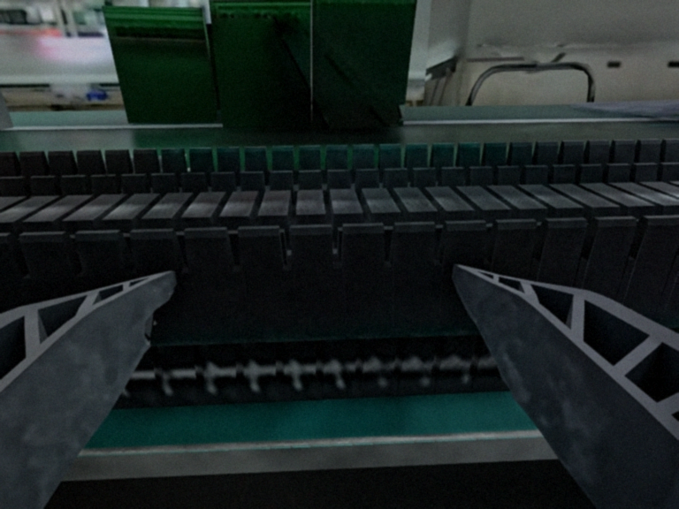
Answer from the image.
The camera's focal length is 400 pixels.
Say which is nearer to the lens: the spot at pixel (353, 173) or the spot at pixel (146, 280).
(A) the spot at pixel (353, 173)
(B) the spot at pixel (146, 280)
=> (B)
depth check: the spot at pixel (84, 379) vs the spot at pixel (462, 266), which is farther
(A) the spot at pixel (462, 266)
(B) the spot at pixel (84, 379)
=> (A)
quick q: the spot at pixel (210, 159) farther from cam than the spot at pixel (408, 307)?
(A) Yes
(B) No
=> (A)
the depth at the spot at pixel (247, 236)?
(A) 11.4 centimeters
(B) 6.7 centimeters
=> (A)
